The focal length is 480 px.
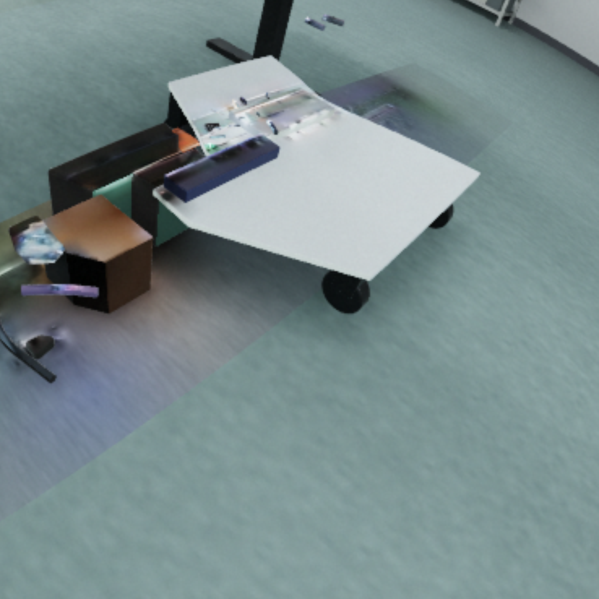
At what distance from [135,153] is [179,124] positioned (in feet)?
0.830

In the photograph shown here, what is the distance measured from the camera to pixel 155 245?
97.6 centimetres

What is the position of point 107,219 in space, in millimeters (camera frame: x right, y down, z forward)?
(-336, -135, 793)

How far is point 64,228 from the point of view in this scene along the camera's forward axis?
2.475 ft

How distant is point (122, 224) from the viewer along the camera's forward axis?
795 millimetres

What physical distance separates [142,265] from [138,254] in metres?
0.036

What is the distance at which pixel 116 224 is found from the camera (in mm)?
791

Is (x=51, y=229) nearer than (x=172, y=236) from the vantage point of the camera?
Yes

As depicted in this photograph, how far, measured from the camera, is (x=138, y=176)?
86.2 centimetres

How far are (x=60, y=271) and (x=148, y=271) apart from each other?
0.536 feet

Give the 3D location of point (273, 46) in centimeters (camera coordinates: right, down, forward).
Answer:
(-7.6, -85.4, 147.4)

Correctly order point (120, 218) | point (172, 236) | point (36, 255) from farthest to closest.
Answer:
point (172, 236) > point (120, 218) > point (36, 255)

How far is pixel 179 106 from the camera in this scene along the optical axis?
107.1 centimetres

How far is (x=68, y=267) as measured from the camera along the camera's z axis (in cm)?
75.4

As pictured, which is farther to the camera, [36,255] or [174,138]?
[174,138]

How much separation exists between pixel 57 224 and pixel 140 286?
19.6 centimetres

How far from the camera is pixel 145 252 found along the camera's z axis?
2.655 ft
